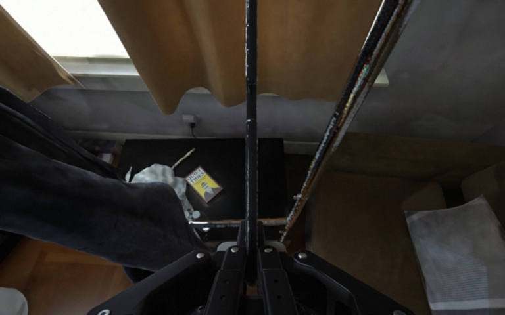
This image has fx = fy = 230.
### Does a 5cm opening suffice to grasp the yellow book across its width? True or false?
False

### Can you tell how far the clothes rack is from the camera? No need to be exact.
17cm

